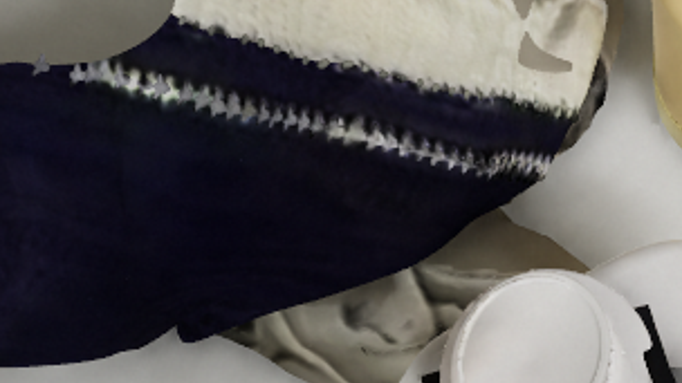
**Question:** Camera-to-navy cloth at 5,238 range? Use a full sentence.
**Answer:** The distance between the camera and the navy cloth at 5,238 comes out to 0.872 meters.

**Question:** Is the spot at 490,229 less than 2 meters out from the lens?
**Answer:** yes

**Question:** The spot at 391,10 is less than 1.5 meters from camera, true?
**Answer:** yes

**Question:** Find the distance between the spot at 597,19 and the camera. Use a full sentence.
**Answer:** From the lens, the spot at 597,19 is about 0.900 meters away.

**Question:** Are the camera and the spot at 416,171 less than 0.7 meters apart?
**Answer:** no

